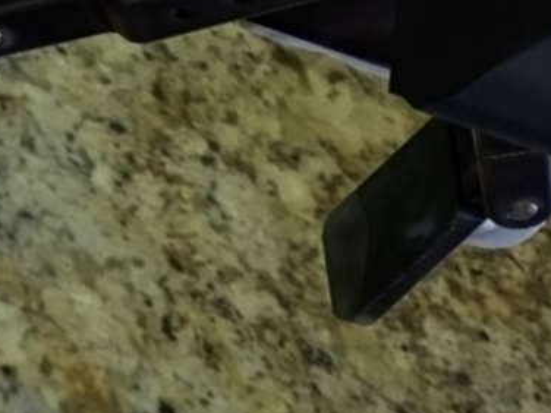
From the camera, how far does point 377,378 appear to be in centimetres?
78.0

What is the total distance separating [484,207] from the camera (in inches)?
21.16

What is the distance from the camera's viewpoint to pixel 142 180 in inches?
30.55

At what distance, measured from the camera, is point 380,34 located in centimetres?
49.3

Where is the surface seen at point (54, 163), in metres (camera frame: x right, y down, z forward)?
(-0.052, -0.010, 0.762)

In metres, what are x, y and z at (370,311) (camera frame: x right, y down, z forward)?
(0.016, 0.018, 0.555)

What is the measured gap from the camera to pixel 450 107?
359 mm

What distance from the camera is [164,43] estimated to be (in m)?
0.813

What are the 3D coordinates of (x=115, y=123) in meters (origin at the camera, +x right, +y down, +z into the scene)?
(-0.039, -0.020, 0.783)

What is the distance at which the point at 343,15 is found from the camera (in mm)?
488

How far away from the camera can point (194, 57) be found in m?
0.816

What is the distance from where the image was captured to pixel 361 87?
0.848m
